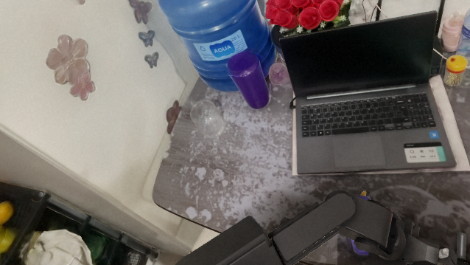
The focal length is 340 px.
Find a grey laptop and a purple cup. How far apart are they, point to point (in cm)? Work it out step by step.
Grey laptop: pixel (369, 133), depth ≈ 85.7 cm
Purple cup: pixel (244, 61), depth ≈ 99.2 cm
Difference in the image plane ≈ 36.8 cm
Depth difference = 99.2 - 85.7 = 13.5 cm
Total distance = √(difference in the image plane² + depth difference²) = √(36.8² + 13.5²) = 39.2 cm
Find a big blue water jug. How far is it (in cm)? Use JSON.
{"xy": [202, 12], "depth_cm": 84.9}
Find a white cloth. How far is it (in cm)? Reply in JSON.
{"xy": [62, 250], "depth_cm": 117.0}
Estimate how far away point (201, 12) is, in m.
0.85
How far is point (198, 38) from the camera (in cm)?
91.7
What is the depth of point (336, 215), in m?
0.54
